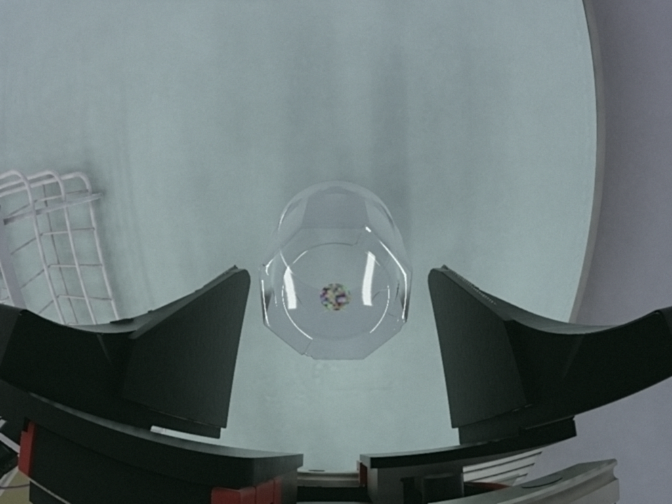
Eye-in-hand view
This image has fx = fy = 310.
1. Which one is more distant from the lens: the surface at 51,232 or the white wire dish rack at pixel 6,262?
The surface at 51,232.
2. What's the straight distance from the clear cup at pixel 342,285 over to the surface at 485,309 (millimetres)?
59 mm.
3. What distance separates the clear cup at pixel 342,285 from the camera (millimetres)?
126 mm.
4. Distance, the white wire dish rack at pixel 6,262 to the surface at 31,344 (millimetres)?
144 mm.
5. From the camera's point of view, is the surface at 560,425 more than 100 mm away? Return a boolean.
False
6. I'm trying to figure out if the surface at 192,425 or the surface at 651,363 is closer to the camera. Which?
The surface at 651,363.
